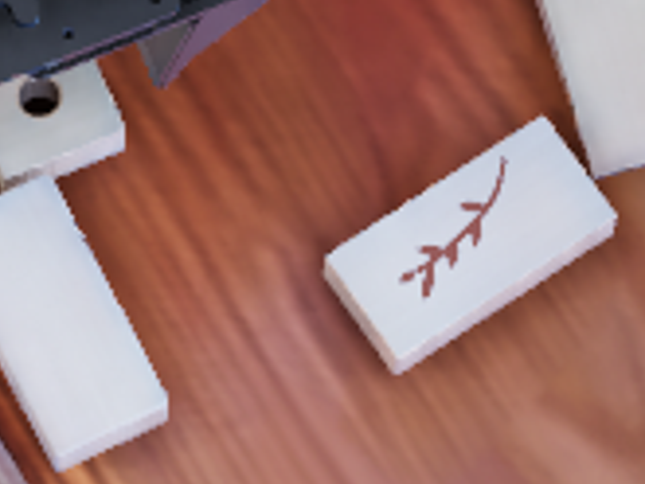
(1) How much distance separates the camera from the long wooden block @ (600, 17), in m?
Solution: 1.29 meters
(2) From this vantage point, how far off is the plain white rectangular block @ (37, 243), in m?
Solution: 1.27 meters
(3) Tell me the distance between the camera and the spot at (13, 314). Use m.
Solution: 1.26 meters
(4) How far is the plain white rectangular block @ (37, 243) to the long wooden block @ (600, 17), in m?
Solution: 0.14 meters
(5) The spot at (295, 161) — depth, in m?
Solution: 1.29 meters
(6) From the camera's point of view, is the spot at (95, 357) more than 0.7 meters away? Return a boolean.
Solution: true
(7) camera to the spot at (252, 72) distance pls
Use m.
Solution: 1.29 meters
